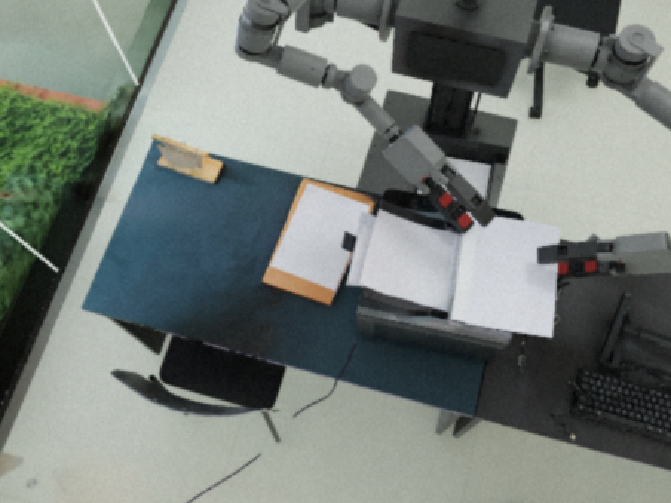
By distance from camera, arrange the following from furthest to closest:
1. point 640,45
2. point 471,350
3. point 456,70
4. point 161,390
point 161,390, point 471,350, point 456,70, point 640,45

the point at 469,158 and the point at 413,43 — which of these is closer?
the point at 413,43

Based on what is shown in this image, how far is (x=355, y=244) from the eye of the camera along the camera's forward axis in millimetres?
1875

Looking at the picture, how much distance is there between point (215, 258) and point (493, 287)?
0.864 m

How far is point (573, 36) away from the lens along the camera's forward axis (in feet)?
5.642

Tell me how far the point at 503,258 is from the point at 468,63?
505mm

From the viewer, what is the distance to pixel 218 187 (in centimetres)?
227.5

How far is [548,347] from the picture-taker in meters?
2.067

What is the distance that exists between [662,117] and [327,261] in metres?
0.989

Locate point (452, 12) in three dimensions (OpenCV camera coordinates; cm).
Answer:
(27.8, -57.2, 169.9)

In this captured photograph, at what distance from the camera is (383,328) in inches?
77.93

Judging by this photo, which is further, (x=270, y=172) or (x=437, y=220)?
(x=270, y=172)

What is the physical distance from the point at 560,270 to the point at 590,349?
1.129 ft

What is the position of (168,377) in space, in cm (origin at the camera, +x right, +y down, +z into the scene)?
(-55.4, 41.8, 234.5)

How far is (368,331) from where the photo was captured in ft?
6.713

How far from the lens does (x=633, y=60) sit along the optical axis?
1678 millimetres

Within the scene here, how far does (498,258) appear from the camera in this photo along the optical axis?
1.833 meters
